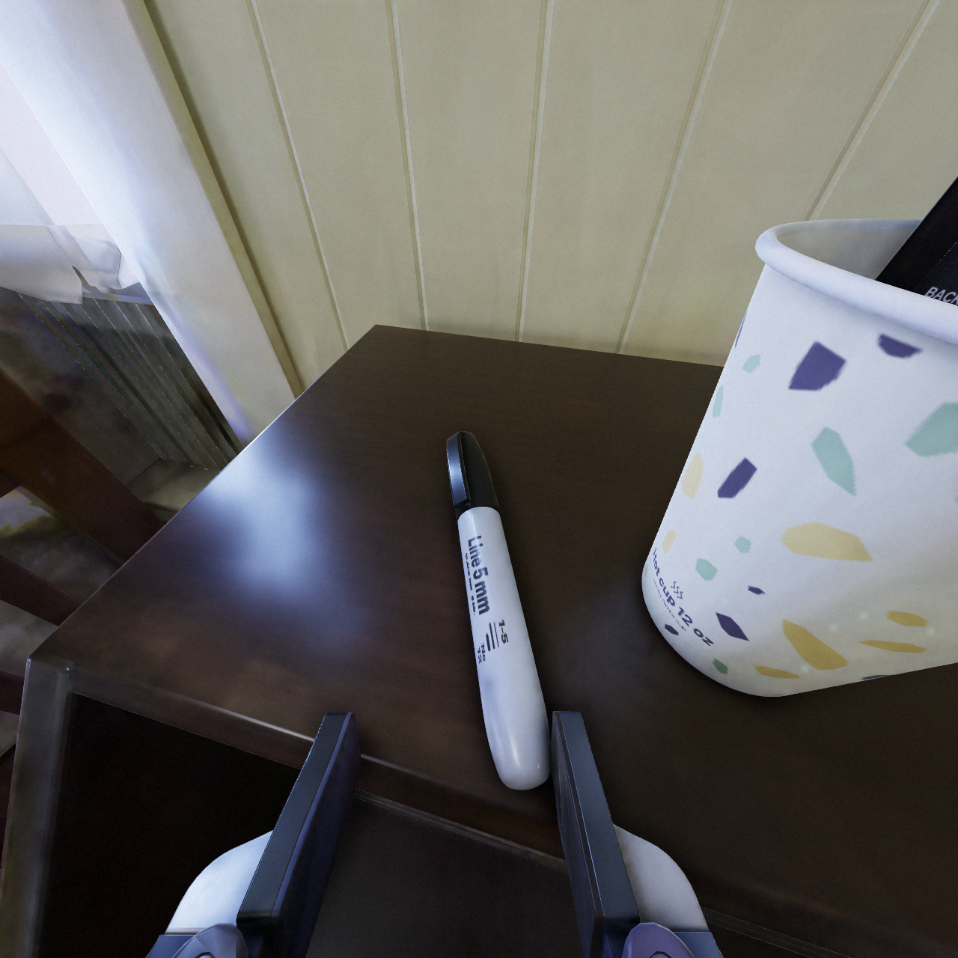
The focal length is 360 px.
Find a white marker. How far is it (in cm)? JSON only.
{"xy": [499, 617], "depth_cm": 11.1}
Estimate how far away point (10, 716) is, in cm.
50.7
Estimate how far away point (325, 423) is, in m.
0.206
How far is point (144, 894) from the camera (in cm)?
15.8
